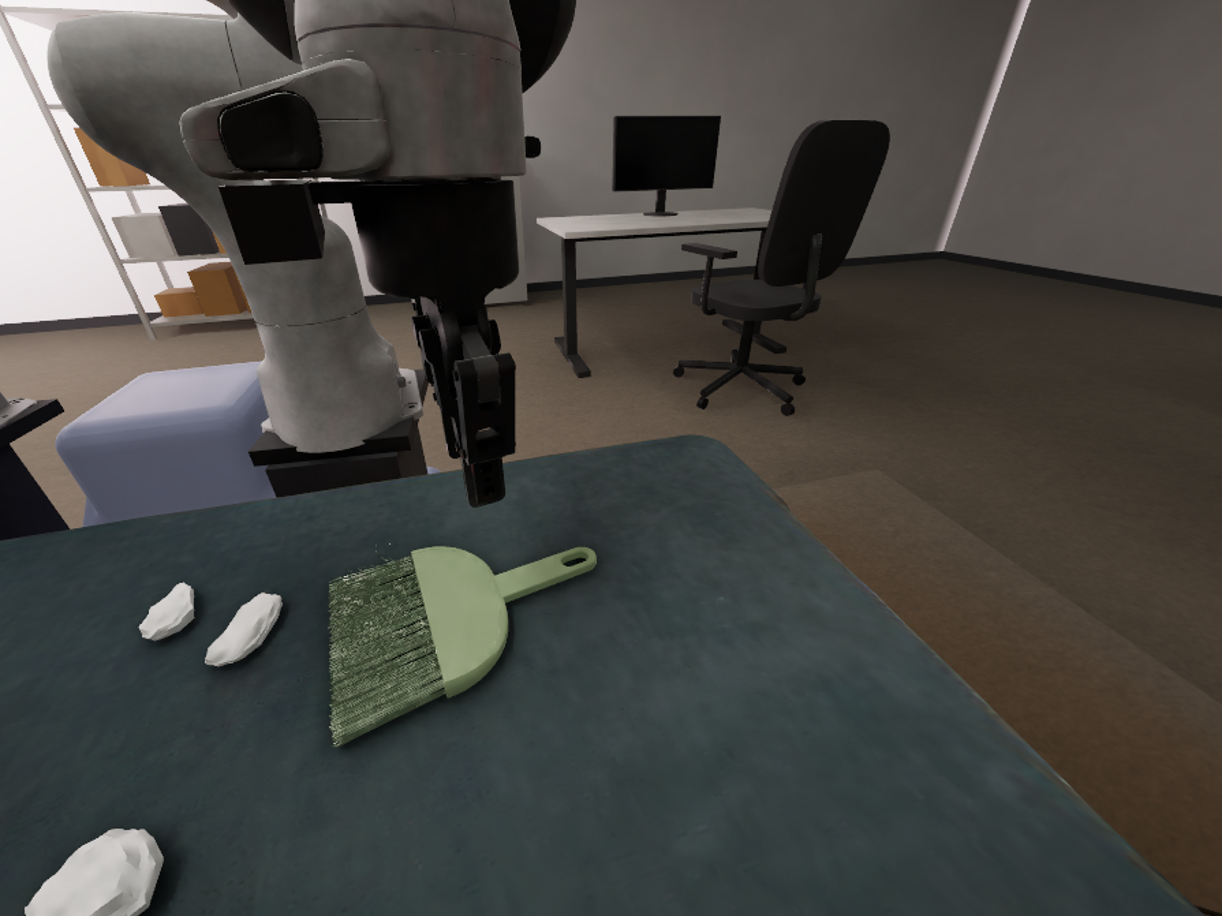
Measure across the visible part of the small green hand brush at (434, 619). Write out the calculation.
Physical size ≈ 19.6 cm
Opposite edges: (329, 666), (592, 550)
Apparent size = √((592 − 329)² + (666 − 550)²) = 287 px
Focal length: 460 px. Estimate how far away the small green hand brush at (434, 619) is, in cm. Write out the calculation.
Depth = focal length × physical size / apparent size = 460 × 19.6 / 287 = 31.4 cm
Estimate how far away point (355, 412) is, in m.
0.511
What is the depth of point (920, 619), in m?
1.122
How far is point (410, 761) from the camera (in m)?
0.251
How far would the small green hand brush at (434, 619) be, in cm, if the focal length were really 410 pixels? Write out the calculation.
Depth = focal length × physical size / apparent size = 410 × 19.6 / 287 = 28.0 cm
